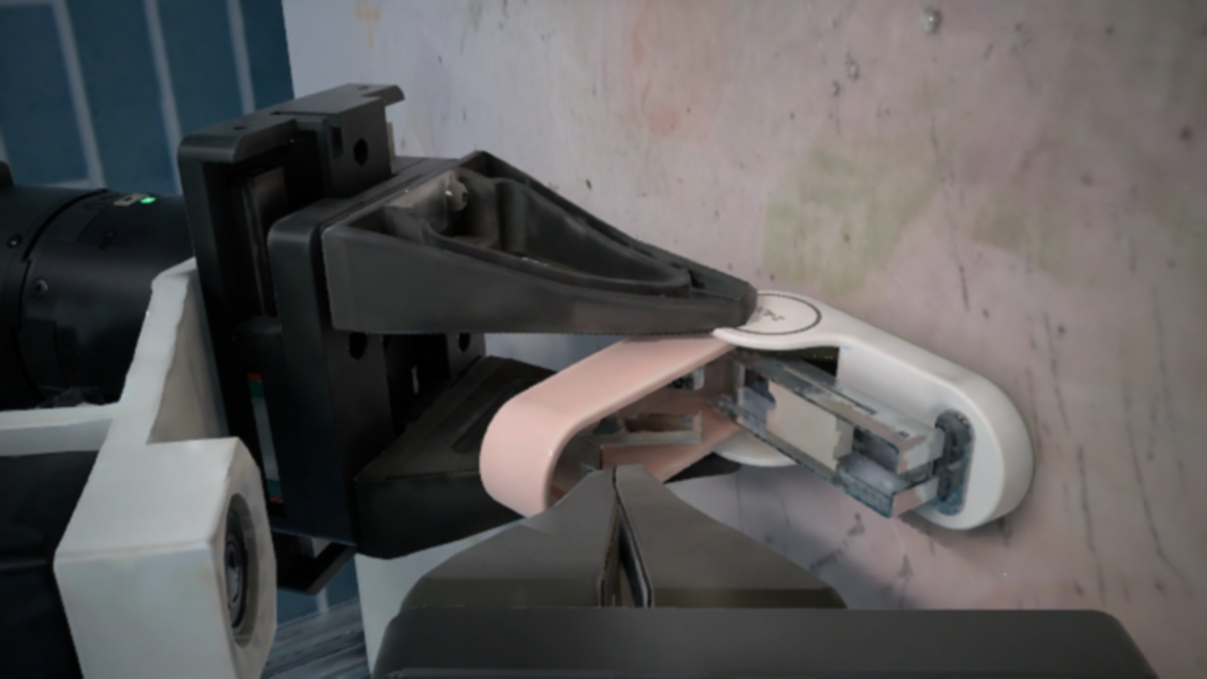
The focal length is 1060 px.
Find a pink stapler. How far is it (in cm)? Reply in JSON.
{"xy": [610, 409], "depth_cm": 17.6}
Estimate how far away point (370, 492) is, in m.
0.210
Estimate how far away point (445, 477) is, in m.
0.209
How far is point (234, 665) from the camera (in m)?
0.144
